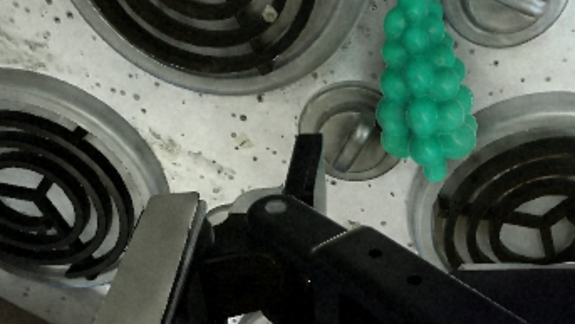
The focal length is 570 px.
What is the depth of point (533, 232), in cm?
29.6
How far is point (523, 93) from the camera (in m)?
0.260
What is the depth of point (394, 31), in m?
0.225
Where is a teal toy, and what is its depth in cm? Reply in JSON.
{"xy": [433, 88], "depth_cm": 22.5}
